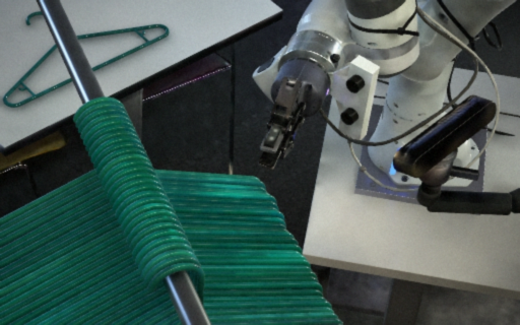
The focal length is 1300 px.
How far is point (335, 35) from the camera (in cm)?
184.7
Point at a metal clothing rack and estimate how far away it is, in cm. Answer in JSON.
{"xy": [74, 58], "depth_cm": 147.6}
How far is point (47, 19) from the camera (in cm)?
153.2
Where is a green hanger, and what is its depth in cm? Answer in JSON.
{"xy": [21, 209], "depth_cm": 149.3}
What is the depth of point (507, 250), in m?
2.473
